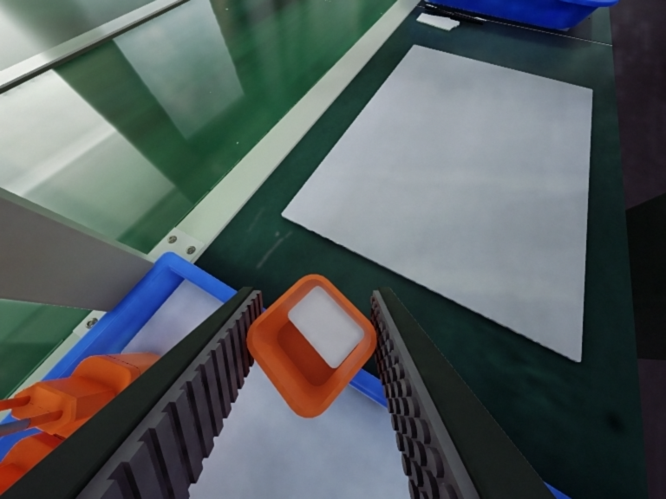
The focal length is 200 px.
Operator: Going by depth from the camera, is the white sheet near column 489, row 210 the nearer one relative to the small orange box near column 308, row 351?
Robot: no
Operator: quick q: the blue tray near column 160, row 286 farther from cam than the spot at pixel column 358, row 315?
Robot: yes
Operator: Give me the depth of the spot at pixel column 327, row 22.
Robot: 0.395 metres
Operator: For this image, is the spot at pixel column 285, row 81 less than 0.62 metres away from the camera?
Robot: yes
